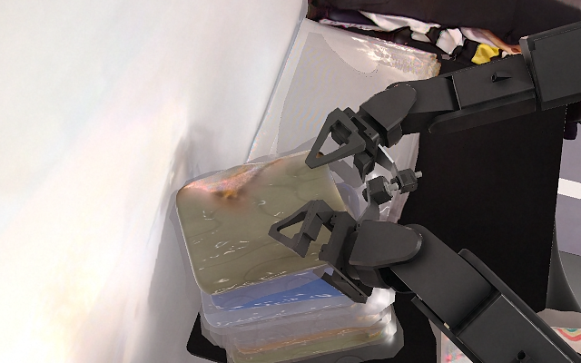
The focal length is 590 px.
depth from camera for the spot at pixel x=322, y=232
Use cm.
=> approx. 77.6 cm
Find the distance between the spot at pixel x=500, y=69 and the camera. Use cm.
=> approx. 83.9 cm
What's the straight distance from the spot at pixel x=500, y=69 over to the spot at pixel x=322, y=232? Use cm.
=> approx. 34.6 cm
Need the closer of the spot at pixel x=513, y=353 and the spot at pixel x=339, y=54 to the camera.
=> the spot at pixel x=513, y=353
Let me check the distance from the spot at pixel x=234, y=200 to the spot at pixel x=326, y=128. Use cm.
=> approx. 15.7 cm
For this image, determine the depth of the spot at pixel x=326, y=128. Use cm.
=> approx. 79.9 cm
Work out which of the spot at pixel x=234, y=200 and the spot at pixel x=350, y=58 is closer to the camera.
=> the spot at pixel x=234, y=200
